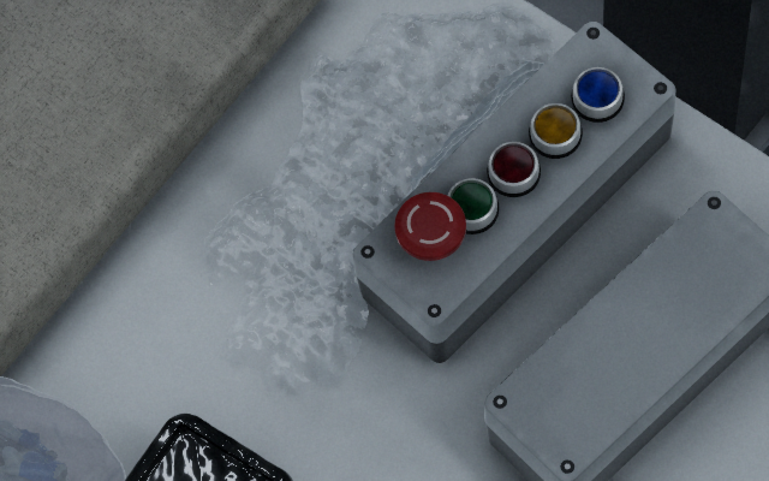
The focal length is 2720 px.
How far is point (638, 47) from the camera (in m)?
2.317
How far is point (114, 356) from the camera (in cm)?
162.4
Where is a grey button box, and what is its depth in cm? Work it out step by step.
Pixel: (486, 199)
Opposite edges: (385, 318), (646, 61)
Size in pixels = √((646 - 385)² + (318 - 61)²) = 366 px
Actual size ≈ 21.6 cm
Distance from the camera = focal length · actual size / size in pixels = 2720 · 21.6 / 366 = 160.5 cm
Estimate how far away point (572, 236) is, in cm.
163.5
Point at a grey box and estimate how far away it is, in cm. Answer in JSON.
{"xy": [711, 292], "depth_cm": 154.5}
